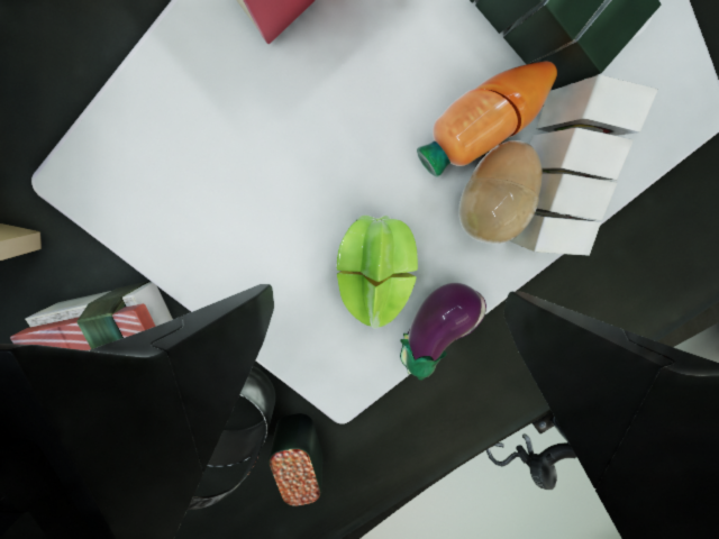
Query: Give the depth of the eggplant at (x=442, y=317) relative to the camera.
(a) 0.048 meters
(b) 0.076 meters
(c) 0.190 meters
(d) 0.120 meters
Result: c
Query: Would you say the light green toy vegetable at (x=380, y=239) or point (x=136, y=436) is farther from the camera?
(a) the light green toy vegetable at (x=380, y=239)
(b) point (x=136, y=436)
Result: a
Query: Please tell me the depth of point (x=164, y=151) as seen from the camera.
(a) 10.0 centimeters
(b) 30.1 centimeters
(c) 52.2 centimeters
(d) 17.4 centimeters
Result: d
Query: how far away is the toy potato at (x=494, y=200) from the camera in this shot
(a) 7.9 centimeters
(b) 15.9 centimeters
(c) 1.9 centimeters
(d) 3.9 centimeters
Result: b
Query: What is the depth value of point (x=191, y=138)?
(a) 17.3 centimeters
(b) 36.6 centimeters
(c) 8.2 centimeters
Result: a
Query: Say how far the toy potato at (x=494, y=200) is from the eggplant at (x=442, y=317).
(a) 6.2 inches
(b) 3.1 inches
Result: b
